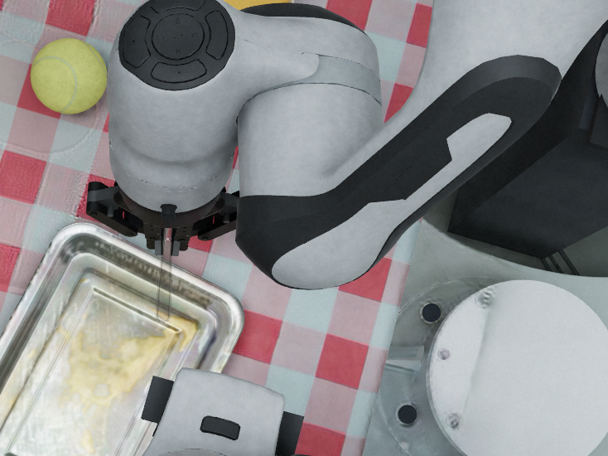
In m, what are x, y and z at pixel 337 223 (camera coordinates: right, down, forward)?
(0.020, -0.003, 0.860)

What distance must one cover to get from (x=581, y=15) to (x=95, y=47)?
25.93 inches

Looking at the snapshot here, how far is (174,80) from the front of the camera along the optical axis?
2.824 feet

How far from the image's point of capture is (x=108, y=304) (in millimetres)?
1282

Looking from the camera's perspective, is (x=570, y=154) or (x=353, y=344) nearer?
(x=353, y=344)

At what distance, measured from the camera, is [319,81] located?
2.963 ft

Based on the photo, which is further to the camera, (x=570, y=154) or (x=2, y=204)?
(x=570, y=154)

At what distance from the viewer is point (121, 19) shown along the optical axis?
1.32m

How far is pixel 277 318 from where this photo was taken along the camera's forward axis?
1.29m

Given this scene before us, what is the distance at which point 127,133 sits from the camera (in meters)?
0.92

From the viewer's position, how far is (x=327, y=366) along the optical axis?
4.239 feet

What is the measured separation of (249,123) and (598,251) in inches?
47.24

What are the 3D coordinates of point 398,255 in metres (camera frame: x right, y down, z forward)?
(0.086, 0.025, 1.313)

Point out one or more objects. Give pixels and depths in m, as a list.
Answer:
- yellow green tennis ball (54, 70): 1.244 m

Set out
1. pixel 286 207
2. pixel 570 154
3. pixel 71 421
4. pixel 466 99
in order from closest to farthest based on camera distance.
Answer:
pixel 466 99
pixel 286 207
pixel 71 421
pixel 570 154

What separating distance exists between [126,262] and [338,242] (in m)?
0.45

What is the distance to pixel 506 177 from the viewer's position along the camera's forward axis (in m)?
1.66

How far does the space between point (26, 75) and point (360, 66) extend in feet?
1.58
